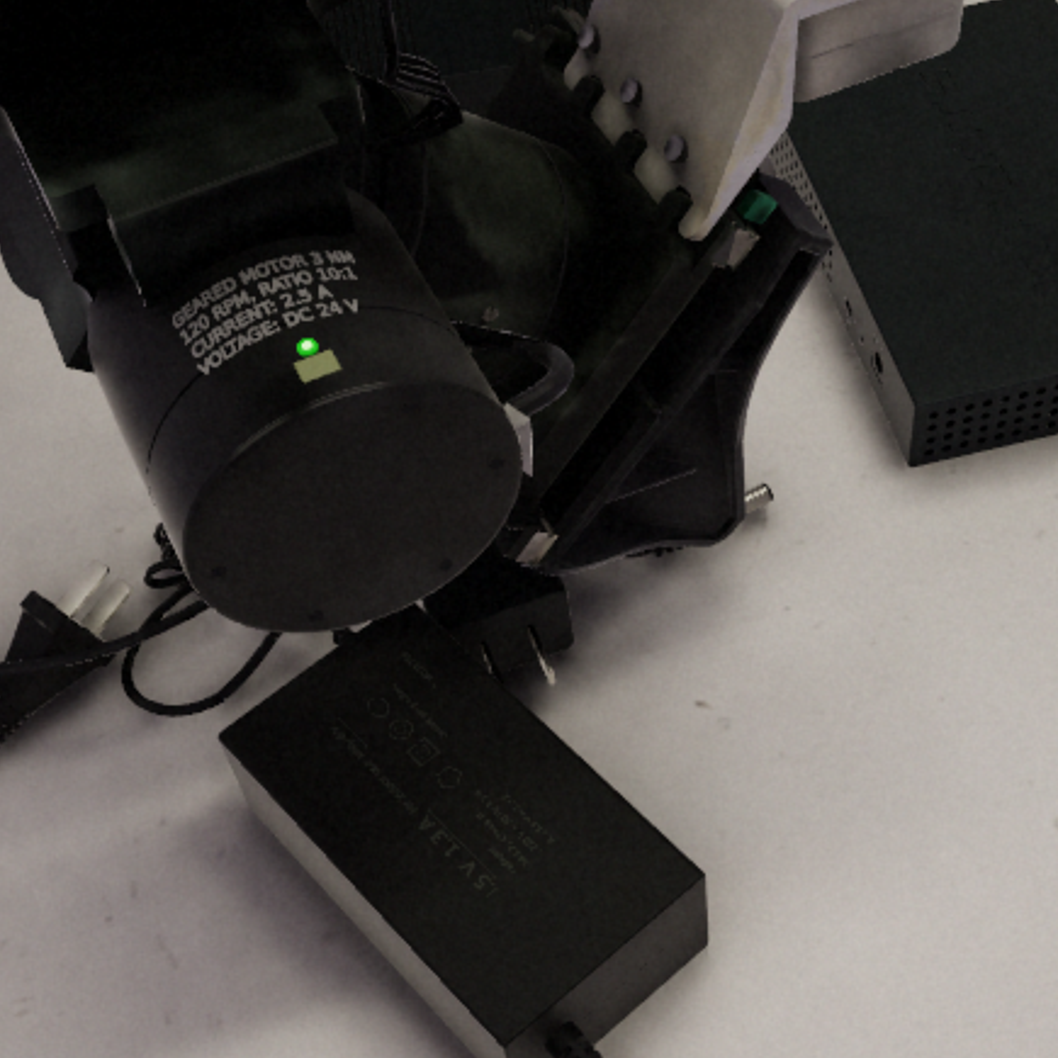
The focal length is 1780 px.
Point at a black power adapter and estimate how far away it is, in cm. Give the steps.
Location: (458, 801)
Opposite edges: (314, 662), (631, 1011)
Apparent size = sqrt((631 - 314)^2 + (1011 - 662)^2) = 471 px
Physical size ≈ 11.1 cm
Depth = focal length * physical size / apparent size = 1780 * 11.1 / 471 = 41.9 cm
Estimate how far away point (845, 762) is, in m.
0.44
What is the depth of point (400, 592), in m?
0.30
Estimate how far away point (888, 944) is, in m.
0.41
